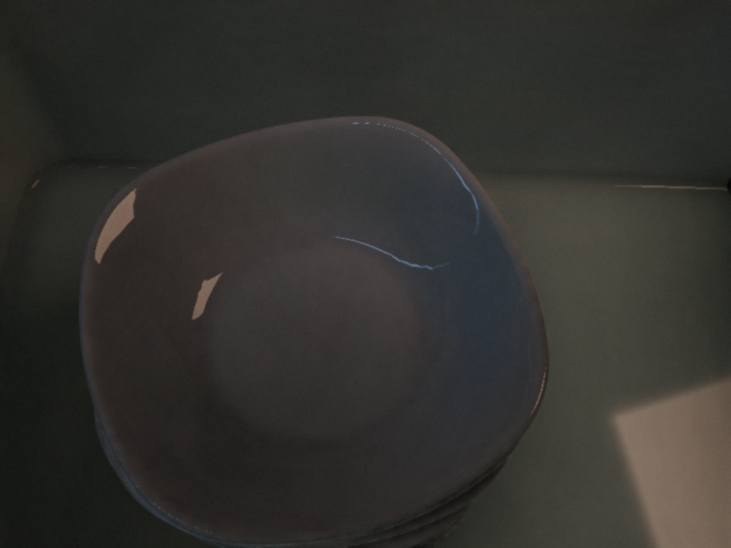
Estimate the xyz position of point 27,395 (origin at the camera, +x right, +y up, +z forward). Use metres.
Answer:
(-0.128, -0.046, 0.295)

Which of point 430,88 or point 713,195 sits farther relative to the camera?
point 713,195

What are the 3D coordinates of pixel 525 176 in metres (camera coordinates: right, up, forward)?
(0.071, 0.043, 0.344)

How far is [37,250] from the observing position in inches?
12.72

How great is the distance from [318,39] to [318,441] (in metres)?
0.147

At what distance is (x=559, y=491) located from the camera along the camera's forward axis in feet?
0.942

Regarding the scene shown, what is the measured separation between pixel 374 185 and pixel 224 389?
0.265 feet

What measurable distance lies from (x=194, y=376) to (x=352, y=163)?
0.275 feet

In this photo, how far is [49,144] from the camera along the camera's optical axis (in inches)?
13.03

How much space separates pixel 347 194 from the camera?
257 millimetres

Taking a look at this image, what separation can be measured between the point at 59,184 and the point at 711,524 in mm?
294

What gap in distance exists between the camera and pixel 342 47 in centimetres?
28.9

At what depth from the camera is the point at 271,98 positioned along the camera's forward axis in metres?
0.310

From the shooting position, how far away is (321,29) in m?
0.282

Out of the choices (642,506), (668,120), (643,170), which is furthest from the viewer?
(643,170)

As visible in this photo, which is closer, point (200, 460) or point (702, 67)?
point (200, 460)

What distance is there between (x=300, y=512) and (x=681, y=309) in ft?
0.649

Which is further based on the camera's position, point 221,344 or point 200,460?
point 221,344

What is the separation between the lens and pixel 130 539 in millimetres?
275

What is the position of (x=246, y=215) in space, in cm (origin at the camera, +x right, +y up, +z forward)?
(-3.9, 1.9, 25.5)

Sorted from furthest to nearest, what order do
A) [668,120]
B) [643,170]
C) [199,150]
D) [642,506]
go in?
[643,170] → [668,120] → [642,506] → [199,150]

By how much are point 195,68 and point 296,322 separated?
0.115 metres

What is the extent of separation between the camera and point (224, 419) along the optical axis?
0.755 feet
